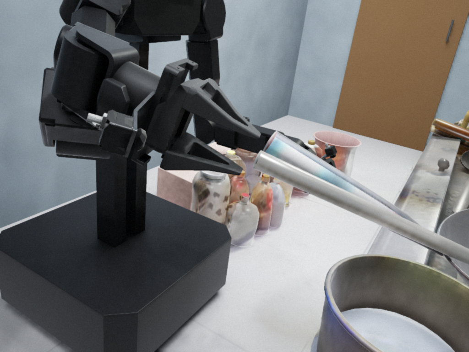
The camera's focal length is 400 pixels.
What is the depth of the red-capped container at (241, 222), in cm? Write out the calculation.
Actual size ≈ 24.7 cm
Edge pixels: (239, 246), (244, 193)
Apparent size = √((244 - 239)² + (246 - 193)²) = 53 px
Depth = focal length × actual size / apparent size = 400 × 24.7 / 53 = 186.4 cm
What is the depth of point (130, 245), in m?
1.347
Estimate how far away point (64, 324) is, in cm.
117.3
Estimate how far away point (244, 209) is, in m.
1.812
